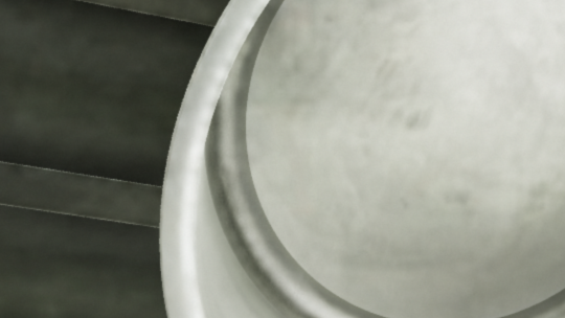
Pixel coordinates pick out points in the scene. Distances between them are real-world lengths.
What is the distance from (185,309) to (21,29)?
0.401 ft

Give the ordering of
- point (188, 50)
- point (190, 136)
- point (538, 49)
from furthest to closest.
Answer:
point (188, 50) → point (538, 49) → point (190, 136)

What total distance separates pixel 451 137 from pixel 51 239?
11.1 centimetres

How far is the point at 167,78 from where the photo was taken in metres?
0.295

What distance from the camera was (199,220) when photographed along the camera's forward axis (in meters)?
0.216

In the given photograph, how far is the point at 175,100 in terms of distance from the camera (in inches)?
11.69

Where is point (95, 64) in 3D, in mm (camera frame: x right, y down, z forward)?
(-48, -24, 292)

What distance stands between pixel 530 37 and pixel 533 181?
0.037 m

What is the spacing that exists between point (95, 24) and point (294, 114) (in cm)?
6.1

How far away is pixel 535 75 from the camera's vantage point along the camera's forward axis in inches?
10.66

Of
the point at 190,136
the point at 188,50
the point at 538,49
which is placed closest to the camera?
the point at 190,136

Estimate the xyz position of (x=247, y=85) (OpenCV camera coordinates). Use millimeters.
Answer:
(-8, -17, 262)

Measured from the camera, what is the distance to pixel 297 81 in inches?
10.35

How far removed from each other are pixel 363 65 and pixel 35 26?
0.086 meters

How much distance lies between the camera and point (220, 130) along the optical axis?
263 millimetres

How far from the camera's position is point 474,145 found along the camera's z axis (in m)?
0.274

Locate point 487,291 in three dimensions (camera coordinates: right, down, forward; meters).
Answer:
(0.053, 0.034, 0.286)

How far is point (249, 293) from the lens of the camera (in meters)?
0.259

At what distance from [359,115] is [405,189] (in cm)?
2.3

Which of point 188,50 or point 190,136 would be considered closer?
point 190,136

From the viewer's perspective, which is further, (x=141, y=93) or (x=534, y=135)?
(x=141, y=93)

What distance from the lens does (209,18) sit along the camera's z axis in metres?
0.261

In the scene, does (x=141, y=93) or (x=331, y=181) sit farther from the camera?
(x=141, y=93)
